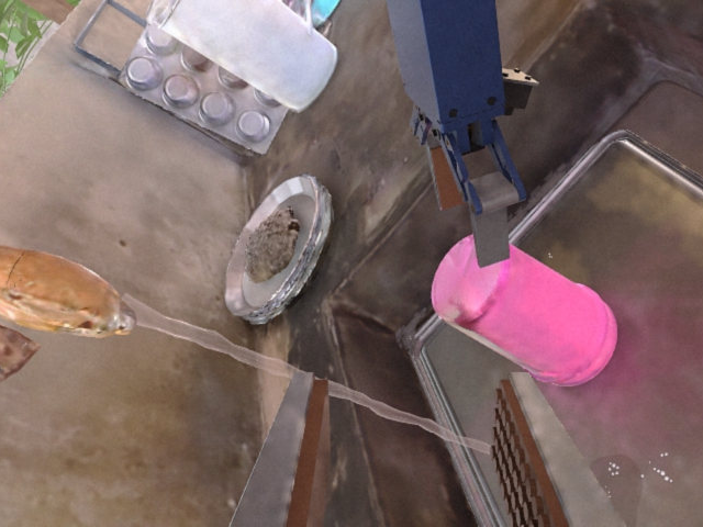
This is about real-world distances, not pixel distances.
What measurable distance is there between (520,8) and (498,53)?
35.9 centimetres

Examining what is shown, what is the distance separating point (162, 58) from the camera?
3.727 ft

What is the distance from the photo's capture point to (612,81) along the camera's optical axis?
58.1 cm

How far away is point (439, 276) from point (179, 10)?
656 mm

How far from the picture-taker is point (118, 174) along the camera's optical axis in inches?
34.71

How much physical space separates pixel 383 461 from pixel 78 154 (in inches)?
24.88

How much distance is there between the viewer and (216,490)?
1.860 ft

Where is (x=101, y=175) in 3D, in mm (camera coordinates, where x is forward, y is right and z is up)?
(851, -355, 126)

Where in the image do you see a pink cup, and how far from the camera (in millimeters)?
[558,328], 450 millimeters

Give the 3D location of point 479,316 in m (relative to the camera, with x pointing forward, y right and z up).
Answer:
(0.427, 0.094, -0.039)

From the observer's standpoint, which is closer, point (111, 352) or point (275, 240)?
point (111, 352)

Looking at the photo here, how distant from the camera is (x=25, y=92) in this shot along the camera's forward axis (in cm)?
88.5

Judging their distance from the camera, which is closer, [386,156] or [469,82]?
[469,82]

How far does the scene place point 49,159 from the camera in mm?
799

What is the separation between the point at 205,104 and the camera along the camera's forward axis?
110.2 cm

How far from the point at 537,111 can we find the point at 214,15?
555 mm

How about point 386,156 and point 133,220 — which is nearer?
point 386,156

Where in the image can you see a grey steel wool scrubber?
(261, 251)

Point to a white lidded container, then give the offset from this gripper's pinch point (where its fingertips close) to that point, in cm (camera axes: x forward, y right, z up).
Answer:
(242, 47), offset (81.2, -18.6, 37.7)

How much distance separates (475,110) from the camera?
33.2 centimetres
